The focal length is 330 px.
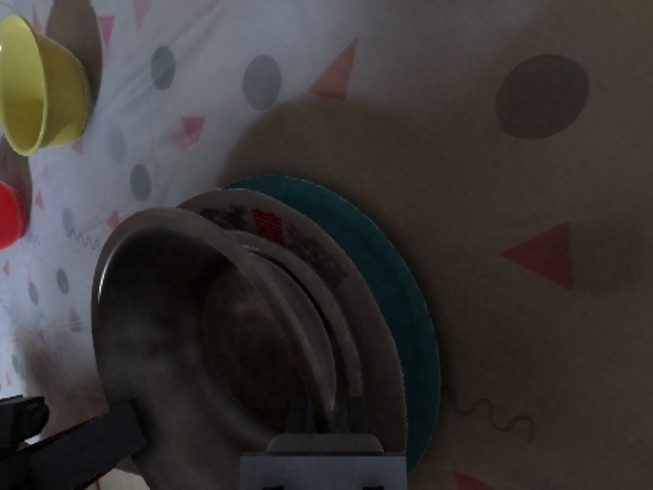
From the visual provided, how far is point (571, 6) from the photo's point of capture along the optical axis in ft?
0.397

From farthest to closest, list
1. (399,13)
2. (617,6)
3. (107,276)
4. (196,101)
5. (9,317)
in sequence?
(9,317), (196,101), (107,276), (399,13), (617,6)

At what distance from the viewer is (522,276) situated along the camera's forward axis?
141 mm

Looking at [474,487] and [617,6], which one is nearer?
[617,6]

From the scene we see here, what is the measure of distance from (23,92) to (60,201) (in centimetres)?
11.2

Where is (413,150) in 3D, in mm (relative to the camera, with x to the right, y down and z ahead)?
(43, -46, 159)

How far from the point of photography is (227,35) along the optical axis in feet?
0.693

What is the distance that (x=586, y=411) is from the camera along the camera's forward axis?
0.135 meters

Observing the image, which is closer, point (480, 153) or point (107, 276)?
point (480, 153)

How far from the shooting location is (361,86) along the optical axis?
0.168 metres

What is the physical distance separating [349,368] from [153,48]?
0.895 feet

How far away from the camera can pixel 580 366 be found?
0.134 m

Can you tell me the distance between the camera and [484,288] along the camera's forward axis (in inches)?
5.91

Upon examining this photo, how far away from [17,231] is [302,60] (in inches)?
18.05

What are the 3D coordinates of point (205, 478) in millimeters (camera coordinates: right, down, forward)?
(-72, 139, 195)

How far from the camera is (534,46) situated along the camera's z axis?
0.422 feet

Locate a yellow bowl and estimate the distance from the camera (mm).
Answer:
[58,97], 280 mm

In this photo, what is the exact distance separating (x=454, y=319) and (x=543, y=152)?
83mm
